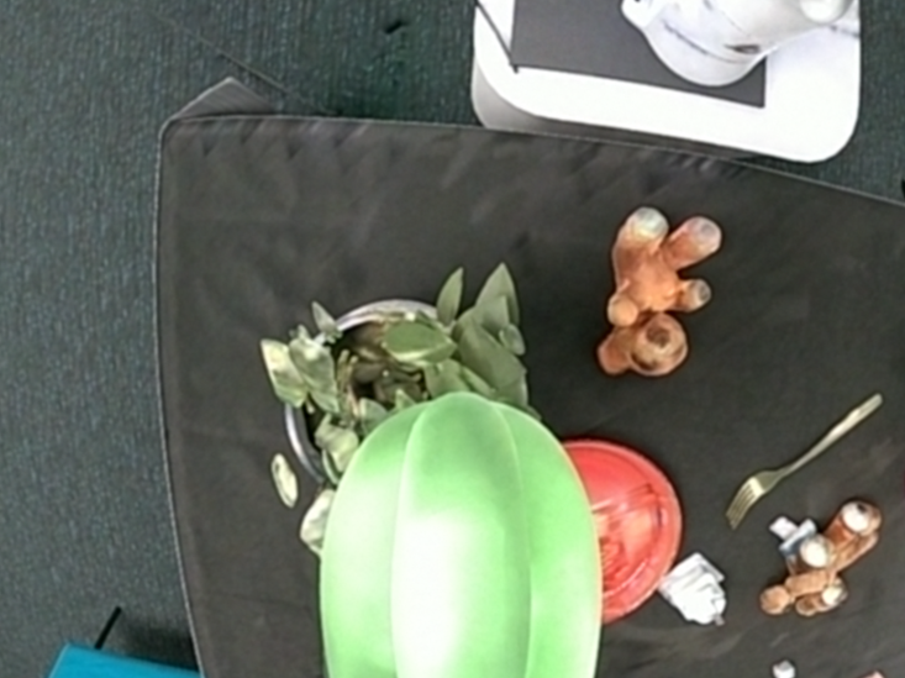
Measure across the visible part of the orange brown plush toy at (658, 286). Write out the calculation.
Physical size ≈ 10.9 cm
Edges: (643, 374), (667, 237)
Apparent size = √((667 − 643)² + (374 − 237)²) = 139 px
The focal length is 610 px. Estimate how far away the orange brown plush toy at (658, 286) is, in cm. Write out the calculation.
Depth = focal length × physical size ÷ apparent size = 610 × 10.9 ÷ 139 = 47.8 cm
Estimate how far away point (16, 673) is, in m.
1.197
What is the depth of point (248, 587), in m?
0.528
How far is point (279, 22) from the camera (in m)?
0.937
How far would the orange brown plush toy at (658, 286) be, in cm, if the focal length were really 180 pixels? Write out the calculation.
Depth = focal length × physical size ÷ apparent size = 180 × 10.9 ÷ 139 = 14.1 cm
